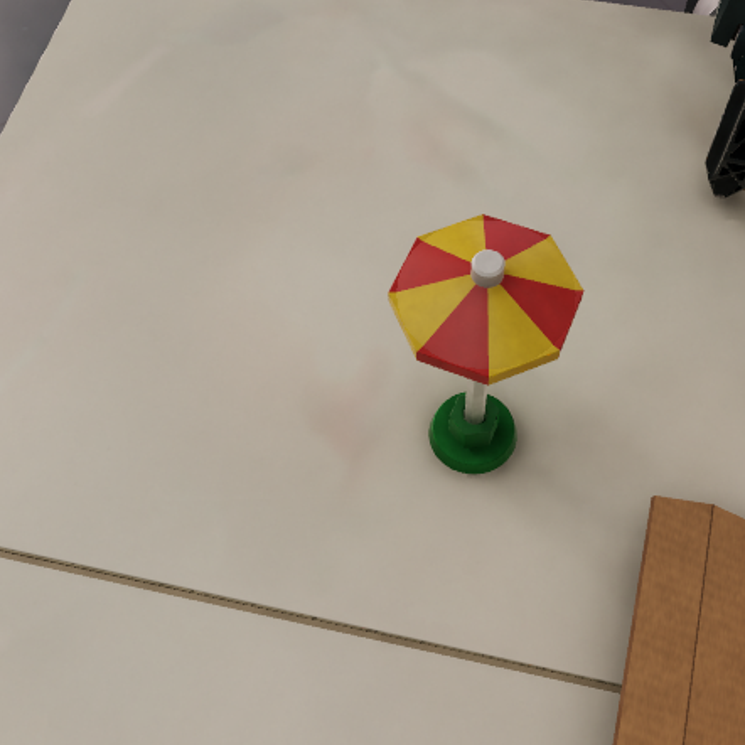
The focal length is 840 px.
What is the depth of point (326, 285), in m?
0.439
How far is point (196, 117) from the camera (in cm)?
49.1
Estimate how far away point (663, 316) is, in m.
0.425
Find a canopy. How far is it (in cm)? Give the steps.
Position in the image: (459, 297)
Endpoints: (401, 269), (569, 327)
Size in pixels = sqrt((569 - 401)^2 + (327 - 269)^2) = 178 px
True size ≈ 6.2 cm
Distance from the camera = focal length * true size / size in pixels = 840 * 6.2 / 178 = 29.3 cm
